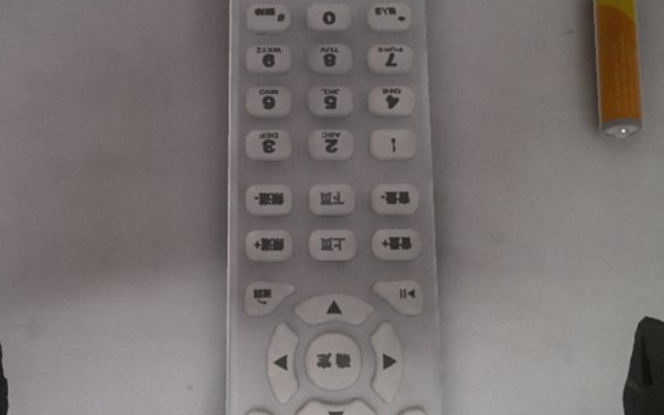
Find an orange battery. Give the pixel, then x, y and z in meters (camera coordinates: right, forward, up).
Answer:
(618, 34), at (0.074, 0.192, 0.045)

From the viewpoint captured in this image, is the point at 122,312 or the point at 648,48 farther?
the point at 648,48

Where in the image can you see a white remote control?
(298,320)

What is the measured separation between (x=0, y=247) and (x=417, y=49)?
0.378 ft

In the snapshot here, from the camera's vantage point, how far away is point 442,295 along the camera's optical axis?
182 millimetres

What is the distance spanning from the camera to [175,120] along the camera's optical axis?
19.0cm

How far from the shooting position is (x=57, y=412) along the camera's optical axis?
0.170 metres

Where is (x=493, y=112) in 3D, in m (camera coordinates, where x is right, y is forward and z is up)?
(0.043, 0.195, 0.025)

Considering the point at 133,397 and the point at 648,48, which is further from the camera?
the point at 648,48

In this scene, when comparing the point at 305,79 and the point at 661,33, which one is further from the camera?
the point at 661,33

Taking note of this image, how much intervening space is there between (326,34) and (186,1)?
0.048 meters

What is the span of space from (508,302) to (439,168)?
0.039 m

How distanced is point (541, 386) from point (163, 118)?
0.386 feet

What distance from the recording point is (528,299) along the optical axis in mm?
183

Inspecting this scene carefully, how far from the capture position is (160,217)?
0.183 metres

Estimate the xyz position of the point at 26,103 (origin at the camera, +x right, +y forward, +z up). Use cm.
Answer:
(-8.1, 18.9, 2.8)

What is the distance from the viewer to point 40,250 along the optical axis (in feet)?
0.588

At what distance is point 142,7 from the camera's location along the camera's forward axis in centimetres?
19.7

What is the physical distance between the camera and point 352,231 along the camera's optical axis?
16.5 cm
